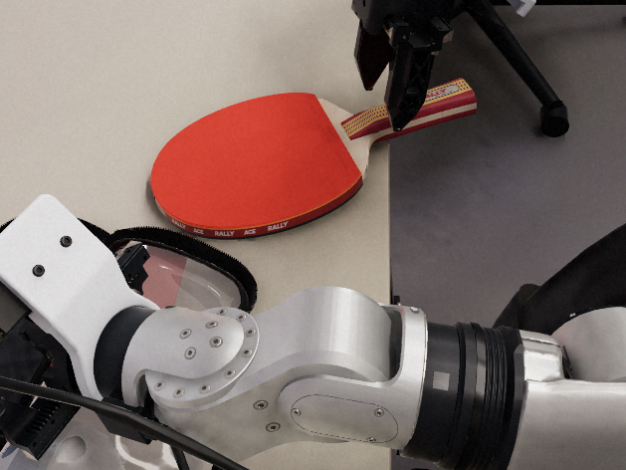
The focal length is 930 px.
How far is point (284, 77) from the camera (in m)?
0.801
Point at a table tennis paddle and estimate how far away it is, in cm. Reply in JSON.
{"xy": [230, 192], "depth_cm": 67.6}
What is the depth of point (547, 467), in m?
0.372
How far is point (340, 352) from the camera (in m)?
0.371
